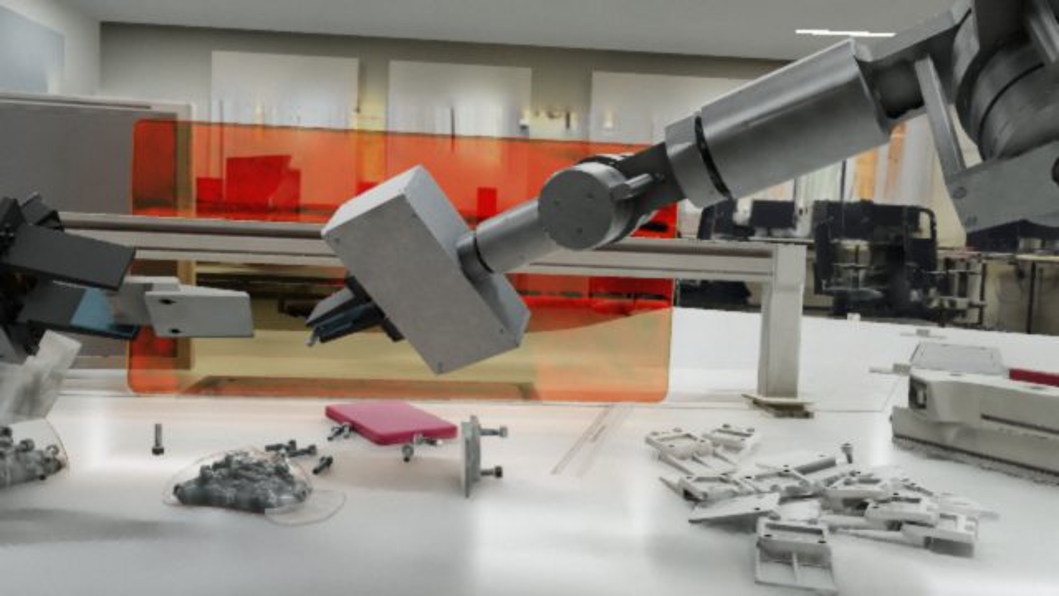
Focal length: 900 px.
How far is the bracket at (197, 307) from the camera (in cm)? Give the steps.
Actual size ≈ 8.7 cm
Endpoints: (109, 307), (249, 307)
Size in the image = 249 - 109 = 140 px
Depth = focal length · actual size / size in the image = 900 · 8.7 / 140 = 55.9 cm
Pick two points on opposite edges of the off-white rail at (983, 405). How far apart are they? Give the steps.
Actual size ≈ 4.8 cm
Endpoints: (981, 425), (988, 376)
Size in the image = √((988 - 981)² + (425 - 376)²) = 49 px
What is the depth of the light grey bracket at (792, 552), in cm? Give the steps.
Actual size ≈ 4.7 cm
Endpoints: (754, 550), (833, 555)
Size in the image = √((833 - 754)² + (555 - 550)²) = 79 px
Depth = focal length · actual size / size in the image = 900 · 4.7 / 79 = 53.5 cm
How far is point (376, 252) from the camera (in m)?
0.667
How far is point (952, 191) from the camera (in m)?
0.384
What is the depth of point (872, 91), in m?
0.487
